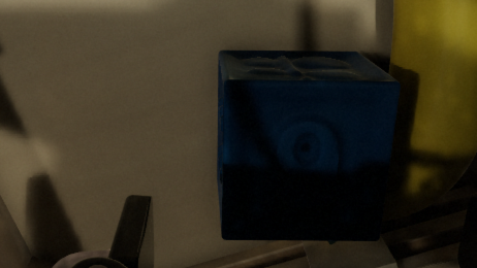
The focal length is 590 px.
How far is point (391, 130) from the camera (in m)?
0.183
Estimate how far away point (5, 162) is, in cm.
24.2
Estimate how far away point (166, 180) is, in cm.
24.6
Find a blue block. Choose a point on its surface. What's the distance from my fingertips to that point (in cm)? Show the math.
Where the fingertips would meet: pixel (304, 205), depth ≈ 17.4 cm
Blue block: pixel (286, 137), depth ≈ 18.3 cm
Ahead = object depth - fingertip depth = 18.3 - 17.4 = 0.9 cm
Right of the fingertips ≈ -0.4 cm
Down from the fingertips ≈ -2.1 cm
Straight-line distance = √(ahead² + right² + down²) = √(0.9² + (-0.4)² + (-2.1)²) = 2.3 cm
